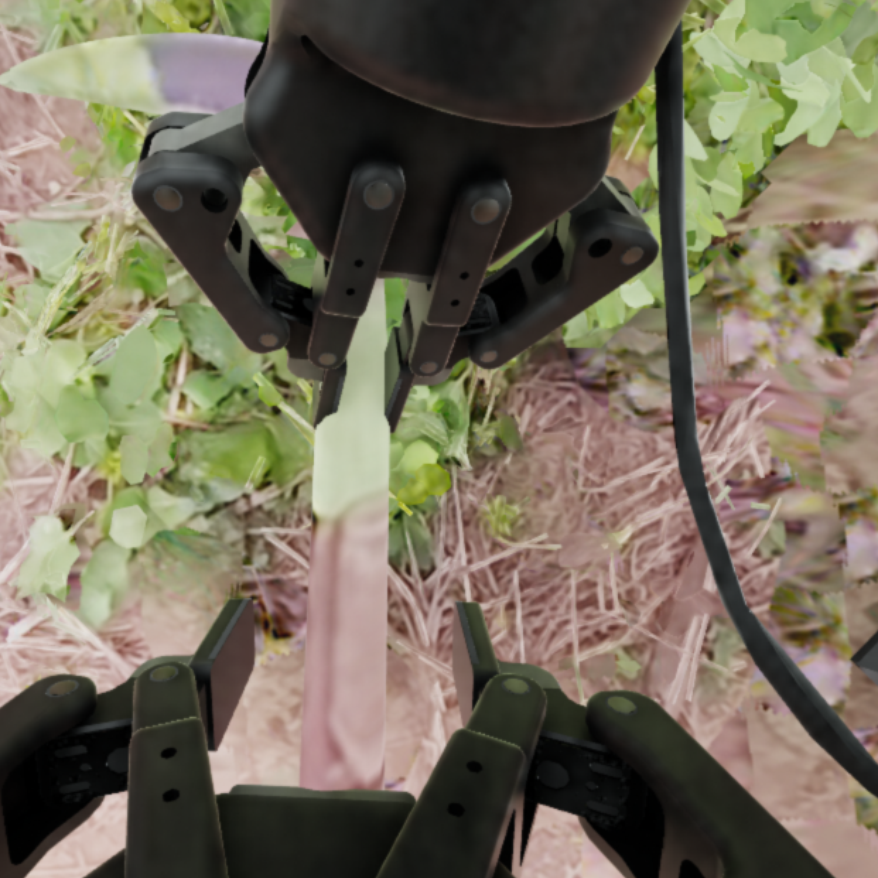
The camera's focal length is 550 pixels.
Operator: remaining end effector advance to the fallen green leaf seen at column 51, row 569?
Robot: ~297 millimetres
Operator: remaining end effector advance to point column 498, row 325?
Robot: ~25 millimetres
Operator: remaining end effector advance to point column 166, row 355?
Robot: ~365 millimetres
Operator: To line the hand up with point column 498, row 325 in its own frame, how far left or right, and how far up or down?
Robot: right: 43 millimetres; up: 87 millimetres
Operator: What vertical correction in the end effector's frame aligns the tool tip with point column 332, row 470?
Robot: up: 39 millimetres
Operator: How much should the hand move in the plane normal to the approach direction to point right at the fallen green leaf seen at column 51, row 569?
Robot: left: 292 millimetres; down: 111 millimetres
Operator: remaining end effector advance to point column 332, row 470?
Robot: ~38 millimetres
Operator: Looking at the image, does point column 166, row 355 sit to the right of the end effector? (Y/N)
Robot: N
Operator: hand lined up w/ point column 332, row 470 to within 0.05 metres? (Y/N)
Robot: Y
